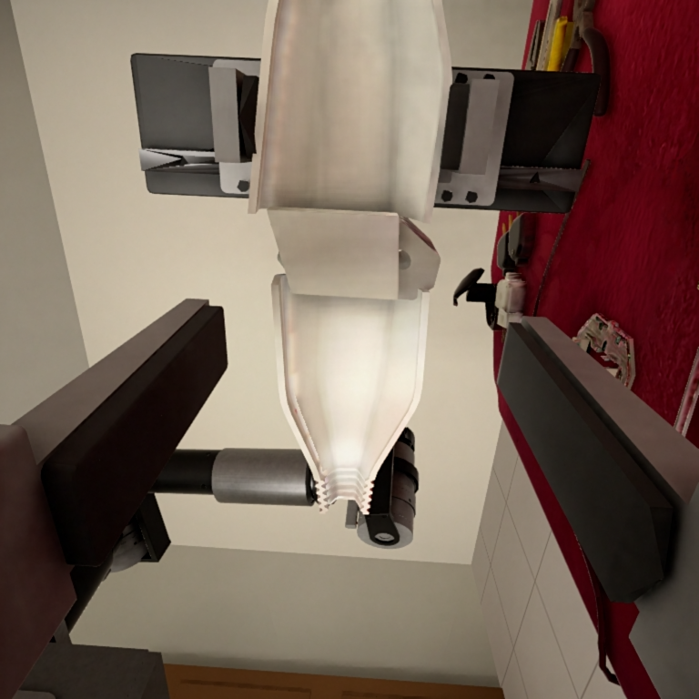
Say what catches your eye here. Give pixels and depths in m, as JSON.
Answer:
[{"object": "white plug adapter", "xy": [510, 307], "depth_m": 0.420}, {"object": "white plug housing", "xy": [346, 145], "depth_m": 0.083}, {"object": "black opened plug shell", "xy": [480, 293], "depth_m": 0.477}, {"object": "thin dark curved strip", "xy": [600, 642], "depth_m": 0.257}]

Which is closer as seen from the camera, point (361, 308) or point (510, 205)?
point (361, 308)

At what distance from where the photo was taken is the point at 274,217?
0.260 feet

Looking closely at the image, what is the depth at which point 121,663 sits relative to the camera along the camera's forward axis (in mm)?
352

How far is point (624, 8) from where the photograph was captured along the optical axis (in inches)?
10.98

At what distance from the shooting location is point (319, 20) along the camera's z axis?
0.239ft

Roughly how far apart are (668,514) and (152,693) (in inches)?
17.22

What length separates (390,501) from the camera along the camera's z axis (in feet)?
1.512

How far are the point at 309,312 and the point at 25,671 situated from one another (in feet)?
0.232

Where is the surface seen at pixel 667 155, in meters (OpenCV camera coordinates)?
(0.161, -0.099, 0.231)

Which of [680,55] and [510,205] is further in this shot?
[680,55]

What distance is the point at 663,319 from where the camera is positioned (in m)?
0.227

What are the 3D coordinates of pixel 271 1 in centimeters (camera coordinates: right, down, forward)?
(-1.1, -4.9, 6.5)

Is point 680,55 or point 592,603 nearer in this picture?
point 680,55

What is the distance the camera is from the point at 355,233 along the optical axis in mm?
81

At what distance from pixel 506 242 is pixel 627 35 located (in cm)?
19.0

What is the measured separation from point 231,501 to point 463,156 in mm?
537

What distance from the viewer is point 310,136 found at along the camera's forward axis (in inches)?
3.20
